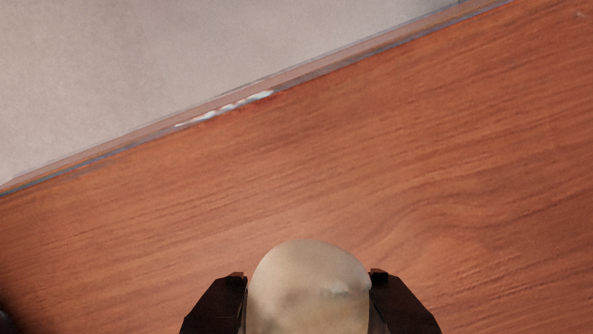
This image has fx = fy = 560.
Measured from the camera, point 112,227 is 28.7 centimeters away.
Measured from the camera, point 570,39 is 26.1 centimeters away.
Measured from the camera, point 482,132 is 27.3 centimeters away.
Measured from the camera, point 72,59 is 97.1 centimeters away.
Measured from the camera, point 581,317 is 30.0 centimeters away.
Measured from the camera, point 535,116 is 27.1 centimeters away.
